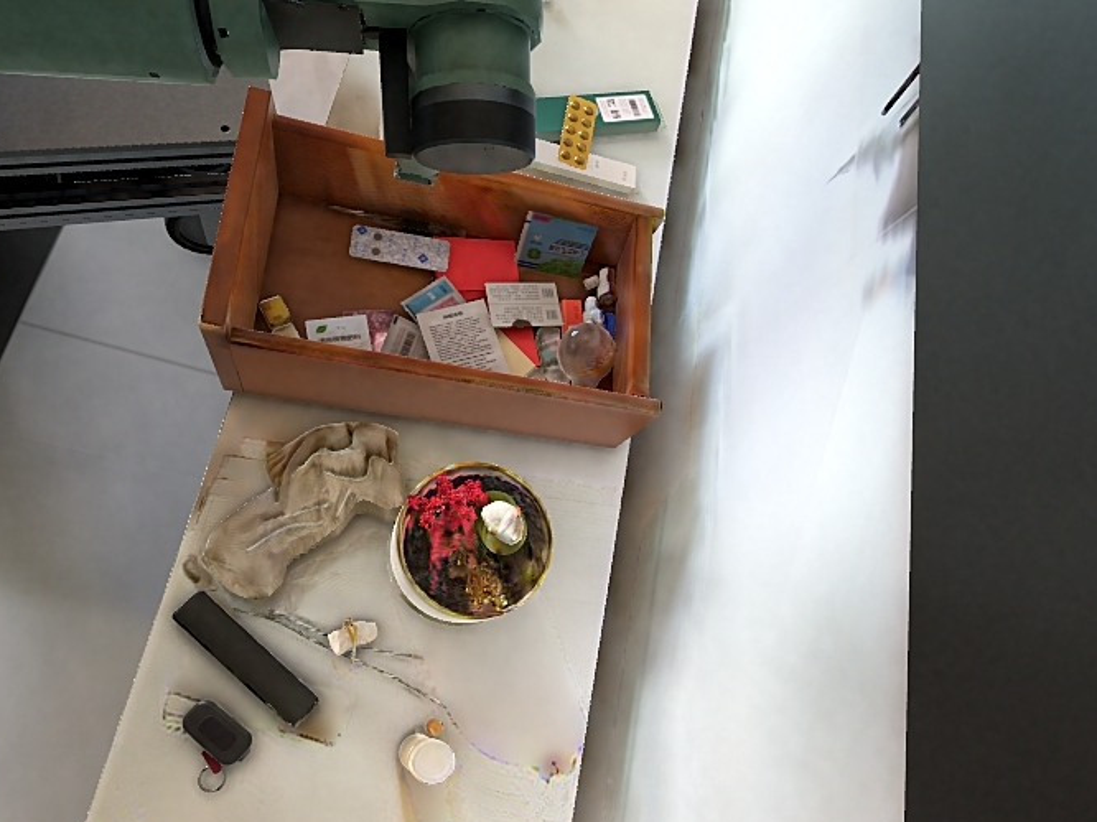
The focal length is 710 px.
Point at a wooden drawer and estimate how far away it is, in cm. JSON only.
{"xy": [310, 277], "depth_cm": 74.8}
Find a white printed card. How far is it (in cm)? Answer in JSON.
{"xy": [509, 303], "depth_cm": 78.3}
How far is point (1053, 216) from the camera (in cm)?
36.6
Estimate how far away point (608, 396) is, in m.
0.691
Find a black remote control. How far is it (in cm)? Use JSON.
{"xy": [279, 695], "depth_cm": 64.7}
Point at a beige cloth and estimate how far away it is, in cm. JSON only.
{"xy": [272, 521], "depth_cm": 67.8}
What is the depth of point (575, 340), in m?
0.747
